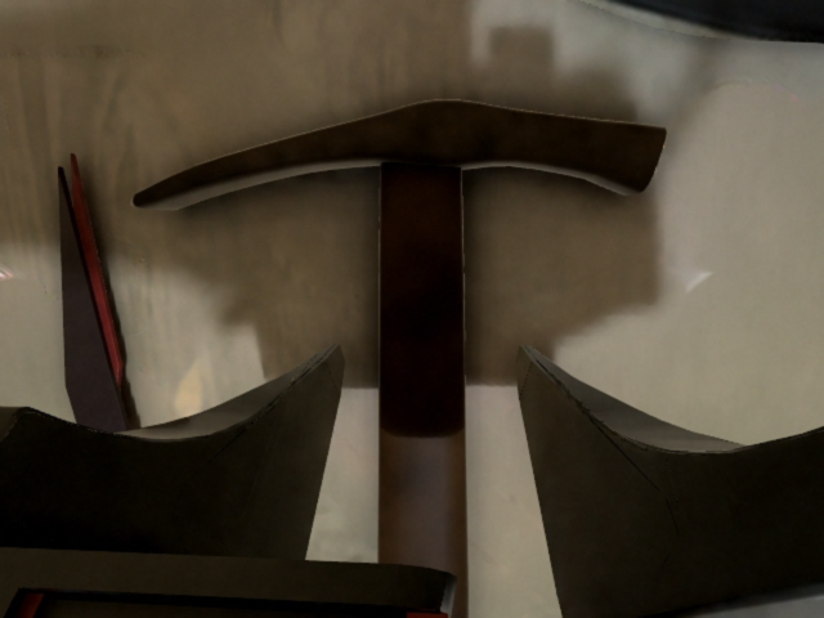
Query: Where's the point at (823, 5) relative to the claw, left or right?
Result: Right.
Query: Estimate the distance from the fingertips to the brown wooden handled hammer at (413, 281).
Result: 2.1 centimetres in a straight line.
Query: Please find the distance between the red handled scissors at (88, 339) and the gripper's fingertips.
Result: The red handled scissors at (88, 339) are 13.0 centimetres away.
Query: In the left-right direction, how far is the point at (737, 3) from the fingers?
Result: Best guess: 9.4 centimetres to the right.
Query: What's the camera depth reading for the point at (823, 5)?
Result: Roughly 13.4 centimetres.
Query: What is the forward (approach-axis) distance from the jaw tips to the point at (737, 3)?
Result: 8.0 centimetres in the pointing direction.
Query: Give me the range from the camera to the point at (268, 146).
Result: Its depth is about 13.2 centimetres.
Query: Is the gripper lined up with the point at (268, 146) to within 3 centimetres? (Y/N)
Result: N
